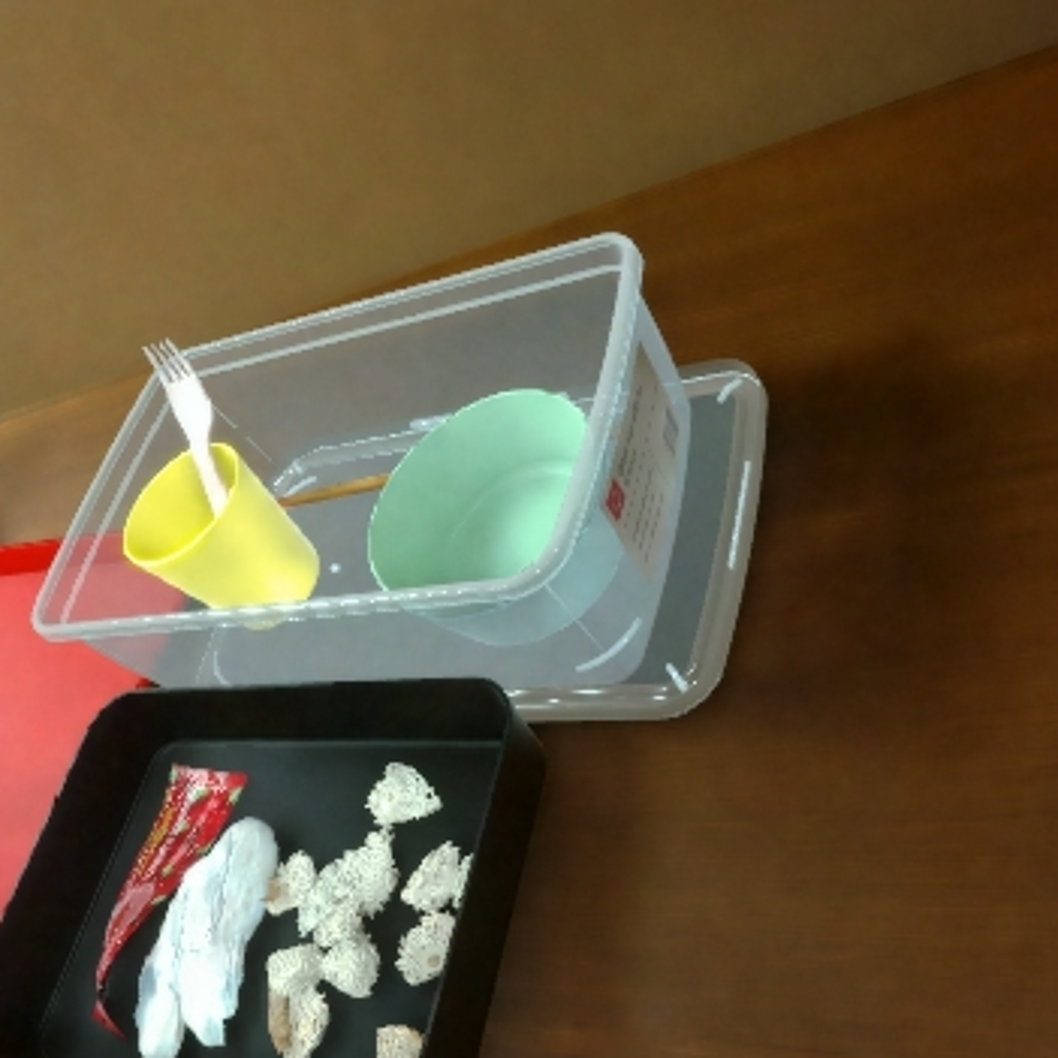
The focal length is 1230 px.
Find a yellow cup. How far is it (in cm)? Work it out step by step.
Position in the image: (269, 565)
Opposite edges: (171, 584), (274, 500)
Size in pixels = sqrt((274 - 171)**2 + (584 - 500)**2) = 133 px
Real size ~ 6.7 cm
Depth = focal length * real size / size in pixels = 1230 * 6.7 / 133 = 62.0 cm
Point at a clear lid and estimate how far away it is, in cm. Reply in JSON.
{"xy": [685, 655], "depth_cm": 51.6}
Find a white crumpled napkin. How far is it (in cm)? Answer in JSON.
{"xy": [212, 923], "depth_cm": 54.6}
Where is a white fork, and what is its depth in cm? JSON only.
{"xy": [182, 390], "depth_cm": 64.8}
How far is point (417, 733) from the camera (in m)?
0.567
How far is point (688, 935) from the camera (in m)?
0.448
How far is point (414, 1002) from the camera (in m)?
0.489
